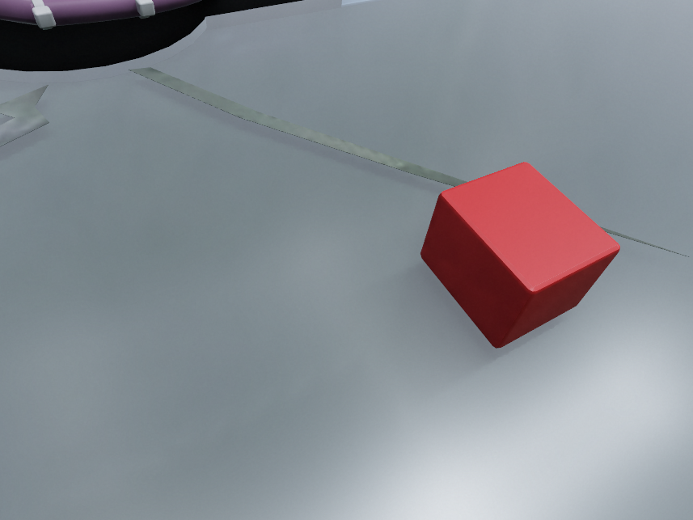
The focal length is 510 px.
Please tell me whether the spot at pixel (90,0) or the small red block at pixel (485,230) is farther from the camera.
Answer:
The spot at pixel (90,0)
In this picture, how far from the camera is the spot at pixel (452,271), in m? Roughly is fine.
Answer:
About 0.10 meters
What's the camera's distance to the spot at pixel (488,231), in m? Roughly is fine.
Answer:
About 0.09 meters
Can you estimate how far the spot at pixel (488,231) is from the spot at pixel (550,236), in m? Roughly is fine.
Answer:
About 0.01 meters
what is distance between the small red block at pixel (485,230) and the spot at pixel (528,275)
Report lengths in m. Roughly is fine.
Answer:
About 0.01 meters
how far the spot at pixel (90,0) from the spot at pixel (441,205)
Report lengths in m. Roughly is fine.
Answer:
About 0.11 meters
